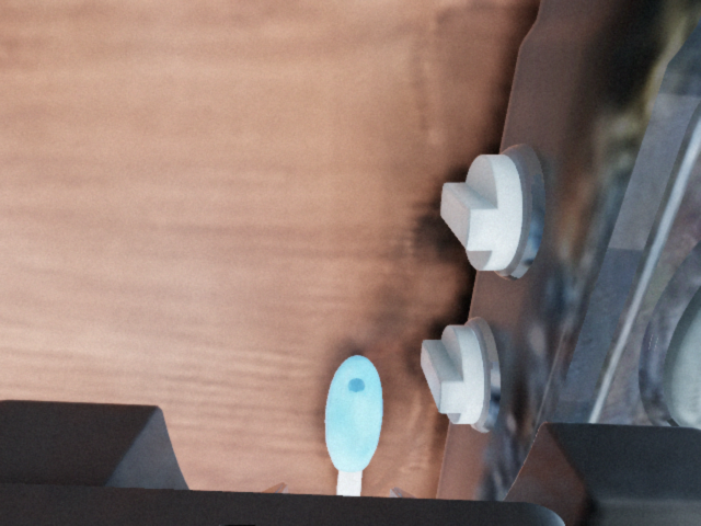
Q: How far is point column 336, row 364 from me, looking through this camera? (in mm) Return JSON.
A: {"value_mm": 148}
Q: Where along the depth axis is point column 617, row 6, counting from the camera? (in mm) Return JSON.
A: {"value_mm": 75}
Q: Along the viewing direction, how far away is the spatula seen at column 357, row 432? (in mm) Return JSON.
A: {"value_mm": 148}
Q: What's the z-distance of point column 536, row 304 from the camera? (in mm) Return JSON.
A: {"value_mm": 97}
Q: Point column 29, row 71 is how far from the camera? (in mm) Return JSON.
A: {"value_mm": 107}
